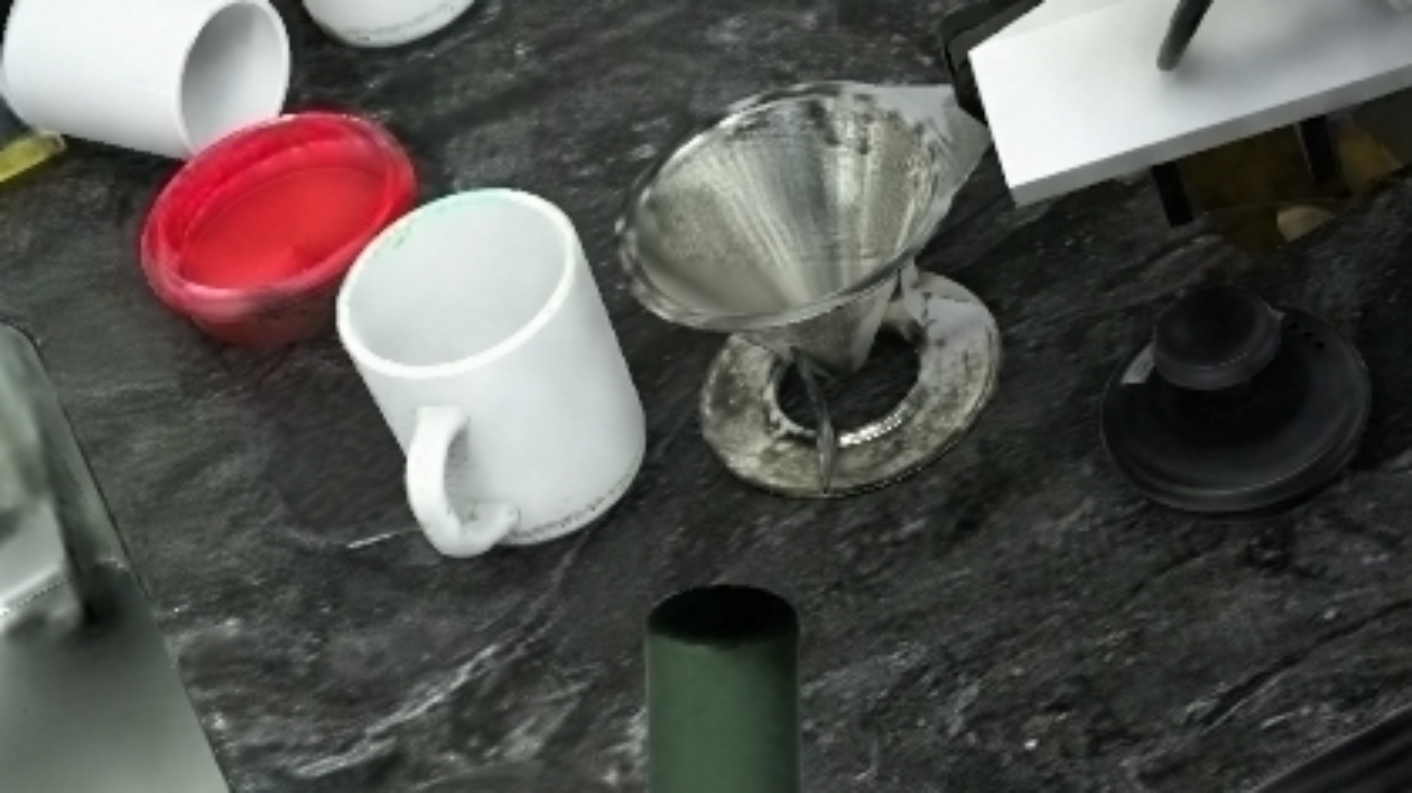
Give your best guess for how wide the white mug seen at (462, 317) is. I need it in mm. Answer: 77 millimeters
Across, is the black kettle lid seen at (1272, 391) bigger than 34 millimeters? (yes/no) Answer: yes
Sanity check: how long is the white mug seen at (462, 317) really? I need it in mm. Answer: 115 millimeters
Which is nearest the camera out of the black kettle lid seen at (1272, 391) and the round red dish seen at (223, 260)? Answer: the black kettle lid
